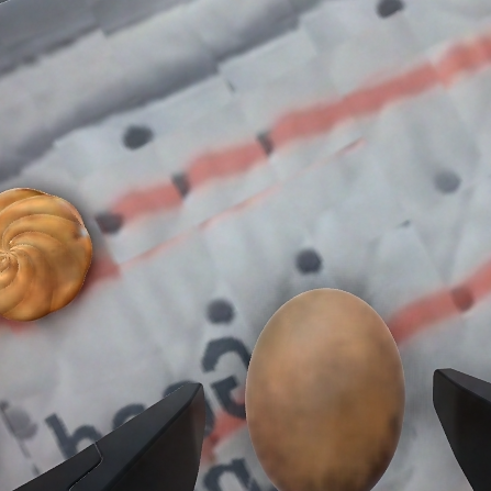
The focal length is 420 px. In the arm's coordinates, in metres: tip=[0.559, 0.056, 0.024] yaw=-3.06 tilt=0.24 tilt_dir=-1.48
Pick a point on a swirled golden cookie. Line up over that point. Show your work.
Swirled golden cookie: pixel (35, 236)
Where the gripper would land: (310, 370)
Offset right in the picture ~ -0.083 m
Offset up in the picture ~ 0.048 m
Picture right, in the arm's axes = (cos(yaw), sin(yaw)) = (cos(-3.06), sin(-3.06)) = (-0.997, -0.082)
Picture up, in the arm's axes = (-sin(yaw), cos(yaw)) = (0.082, -0.997)
Move = offset right * picture right + offset up * picture up = -0.083 * (-0.997, -0.082) + 0.048 * (0.082, -0.997) = (0.087, -0.041) m
New position = tip + move = (0.559, 0.056) + (0.087, -0.041) = (0.646, 0.015) m
Length of the move = sqrt(0.087**2 + (-0.041)**2) = 0.096 m
Already lined up (within 0.02 m)? 0.096 >= 0.02, so no
